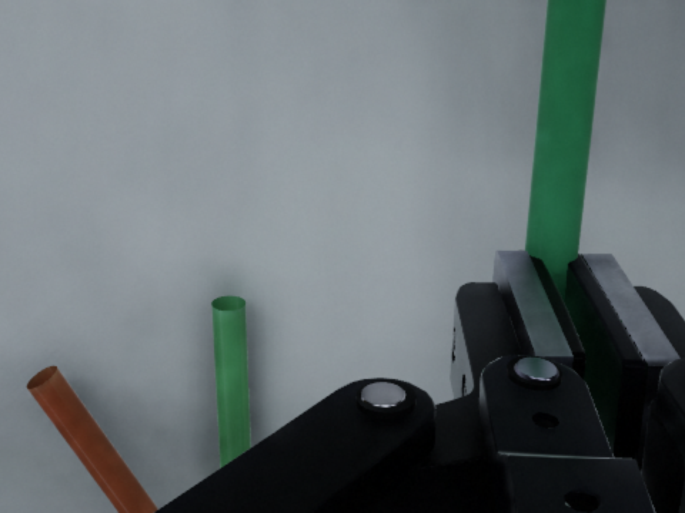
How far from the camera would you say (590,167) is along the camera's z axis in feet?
0.74

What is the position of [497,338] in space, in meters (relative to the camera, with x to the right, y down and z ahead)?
(0.021, 0.011, 0.142)

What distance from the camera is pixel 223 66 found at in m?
0.22

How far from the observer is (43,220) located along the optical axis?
237 millimetres

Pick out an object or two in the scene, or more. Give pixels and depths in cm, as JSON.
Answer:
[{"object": "orange straw", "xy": [44, 392], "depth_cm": 22.1}, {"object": "green straw", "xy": [577, 89], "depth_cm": 14.8}]

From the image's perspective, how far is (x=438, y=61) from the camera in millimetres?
217

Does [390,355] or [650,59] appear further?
[390,355]

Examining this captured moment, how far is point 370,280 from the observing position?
0.24 m

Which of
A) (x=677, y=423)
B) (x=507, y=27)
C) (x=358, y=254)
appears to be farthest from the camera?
(x=358, y=254)

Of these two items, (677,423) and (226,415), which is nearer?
(677,423)

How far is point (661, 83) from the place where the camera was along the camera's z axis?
21.7 cm

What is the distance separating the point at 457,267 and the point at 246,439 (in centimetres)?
6.5

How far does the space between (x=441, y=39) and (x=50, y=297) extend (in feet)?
0.35

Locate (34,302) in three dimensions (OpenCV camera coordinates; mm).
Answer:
(-72, 11, 245)

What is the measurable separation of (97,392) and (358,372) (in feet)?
0.21

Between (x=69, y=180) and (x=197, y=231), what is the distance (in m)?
0.03

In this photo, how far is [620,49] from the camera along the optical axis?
0.704 feet

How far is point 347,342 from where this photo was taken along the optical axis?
245mm
